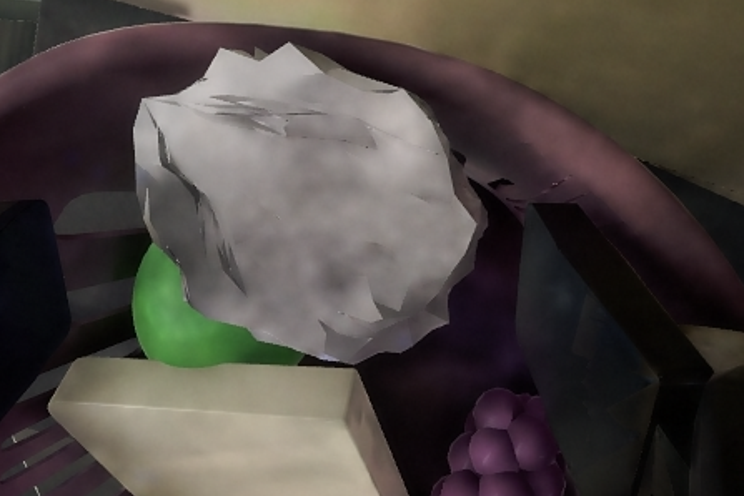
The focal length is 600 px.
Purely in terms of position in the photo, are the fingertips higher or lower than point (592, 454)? In the photo, the fingertips appear higher than point (592, 454).
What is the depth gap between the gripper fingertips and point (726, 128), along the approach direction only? About 51 mm.
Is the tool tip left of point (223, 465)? No
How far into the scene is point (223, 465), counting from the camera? About 142 mm from the camera.
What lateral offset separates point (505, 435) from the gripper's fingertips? It comes to 45 mm to the right.
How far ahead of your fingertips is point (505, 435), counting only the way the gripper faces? 30 mm more.
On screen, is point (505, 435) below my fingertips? Yes.
